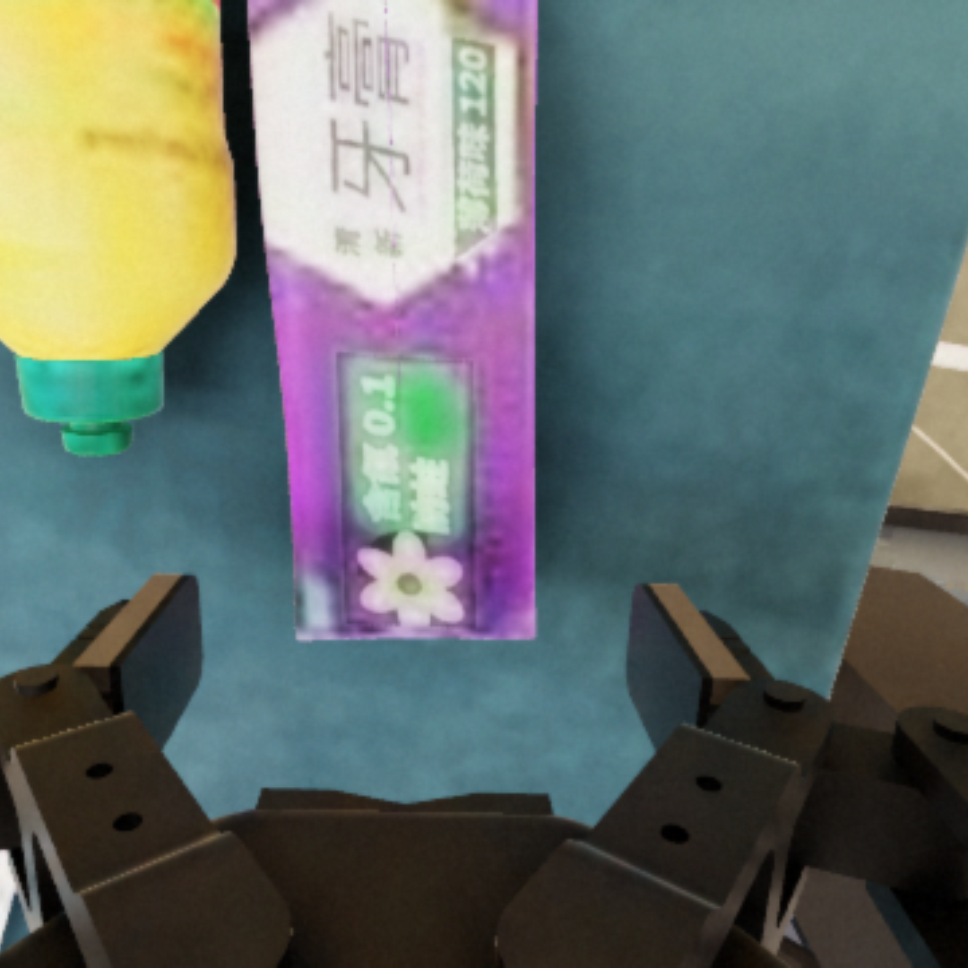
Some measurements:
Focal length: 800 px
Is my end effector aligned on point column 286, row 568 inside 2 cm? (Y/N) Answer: N.
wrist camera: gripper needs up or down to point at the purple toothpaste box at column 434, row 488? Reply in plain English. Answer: Shift up.
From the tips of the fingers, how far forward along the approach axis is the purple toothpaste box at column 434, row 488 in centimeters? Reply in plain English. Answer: Close to 2.1 cm.
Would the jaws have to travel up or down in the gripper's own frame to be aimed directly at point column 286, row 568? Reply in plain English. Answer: For pointing at point column 286, row 568, the required vertical shift in the tool frame is down.
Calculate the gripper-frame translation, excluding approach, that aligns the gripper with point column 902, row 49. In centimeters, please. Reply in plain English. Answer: 10.7 cm right and 11.0 cm up to line up with point column 902, row 49.
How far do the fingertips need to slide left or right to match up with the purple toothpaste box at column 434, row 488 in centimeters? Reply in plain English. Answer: From here, 0.4 cm right.
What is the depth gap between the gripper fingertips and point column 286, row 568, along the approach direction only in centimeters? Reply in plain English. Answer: About 6.2 cm along the axis.
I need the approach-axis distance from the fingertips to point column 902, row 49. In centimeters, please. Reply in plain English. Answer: That'd be 5.9 cm.
